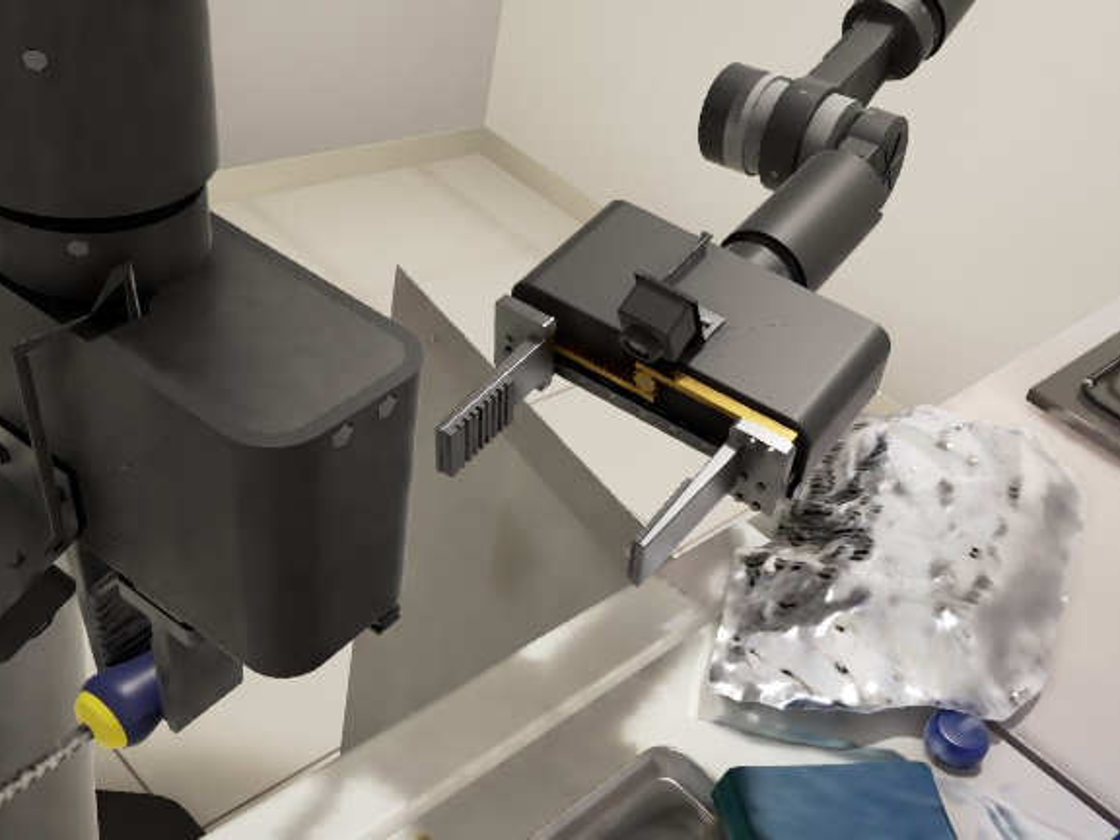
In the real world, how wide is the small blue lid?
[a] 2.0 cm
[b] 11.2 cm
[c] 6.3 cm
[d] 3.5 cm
[d]
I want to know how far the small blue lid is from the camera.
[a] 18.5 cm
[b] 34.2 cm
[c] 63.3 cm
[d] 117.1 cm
[c]
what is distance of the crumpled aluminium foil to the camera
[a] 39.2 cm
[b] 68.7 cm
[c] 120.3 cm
[b]
